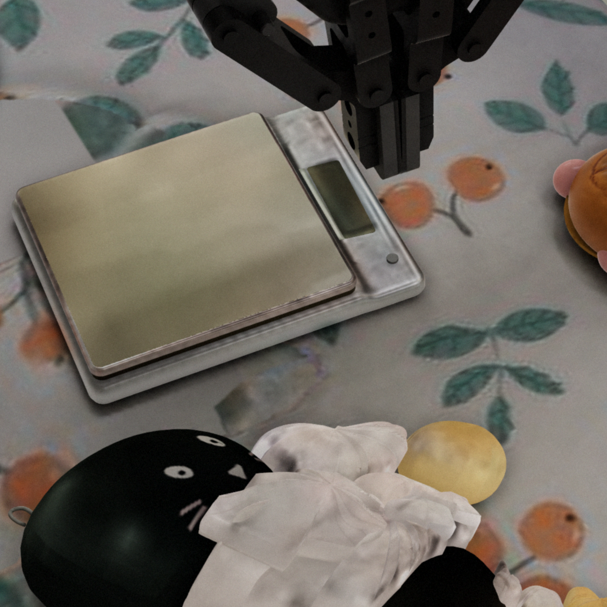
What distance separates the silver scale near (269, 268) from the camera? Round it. roughly 70 cm
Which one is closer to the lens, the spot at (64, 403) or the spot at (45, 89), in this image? the spot at (64, 403)
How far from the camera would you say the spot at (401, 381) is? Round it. roughly 69 cm
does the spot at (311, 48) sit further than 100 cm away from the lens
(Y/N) N
